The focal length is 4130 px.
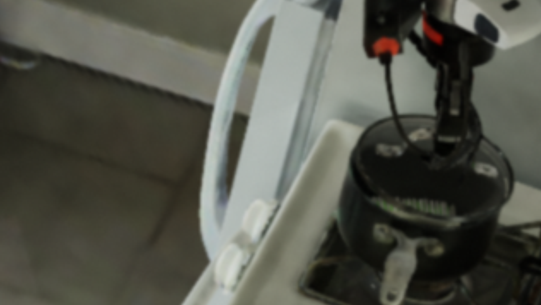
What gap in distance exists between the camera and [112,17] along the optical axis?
5.946 meters

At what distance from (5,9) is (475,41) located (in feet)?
6.461

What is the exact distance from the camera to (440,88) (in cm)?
414.4

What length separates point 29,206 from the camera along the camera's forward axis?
5.718m

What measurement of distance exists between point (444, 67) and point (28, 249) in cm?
157.8

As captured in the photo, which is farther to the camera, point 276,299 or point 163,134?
point 163,134

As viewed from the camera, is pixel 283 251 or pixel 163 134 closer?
pixel 283 251

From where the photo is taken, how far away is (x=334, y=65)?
4.469 m

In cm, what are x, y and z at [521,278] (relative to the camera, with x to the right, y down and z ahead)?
(26.4, 13.2, 435.0)

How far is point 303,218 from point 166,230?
4.618 ft

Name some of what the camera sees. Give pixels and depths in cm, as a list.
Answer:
- grate (516, 278): 427.8 cm
- black pot (459, 256): 420.7 cm

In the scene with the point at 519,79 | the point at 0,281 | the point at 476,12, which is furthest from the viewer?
the point at 0,281

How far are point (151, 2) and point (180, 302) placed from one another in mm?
514

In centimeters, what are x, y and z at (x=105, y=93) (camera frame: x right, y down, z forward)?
(-23.8, -8.5, 595.2)

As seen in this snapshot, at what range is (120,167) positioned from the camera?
229.34 inches

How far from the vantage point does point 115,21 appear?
594.2 cm

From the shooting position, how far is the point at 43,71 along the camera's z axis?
596.6cm

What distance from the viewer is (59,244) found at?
18.590 feet
